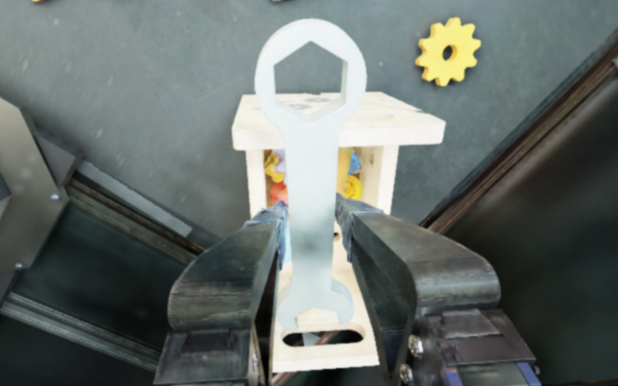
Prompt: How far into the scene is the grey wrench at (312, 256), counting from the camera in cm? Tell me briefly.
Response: Approximately 16 centimeters.

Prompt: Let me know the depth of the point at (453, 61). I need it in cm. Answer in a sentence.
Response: It's about 30 centimeters away.

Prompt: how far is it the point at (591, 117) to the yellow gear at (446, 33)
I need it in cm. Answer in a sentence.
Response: That's roughly 16 centimeters.

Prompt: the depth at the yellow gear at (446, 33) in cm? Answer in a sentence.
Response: I'd say 29 centimeters.

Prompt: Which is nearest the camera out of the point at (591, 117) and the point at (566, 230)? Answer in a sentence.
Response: The nearer one is the point at (566, 230).

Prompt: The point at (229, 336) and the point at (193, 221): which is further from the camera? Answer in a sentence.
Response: The point at (193, 221) is further away.

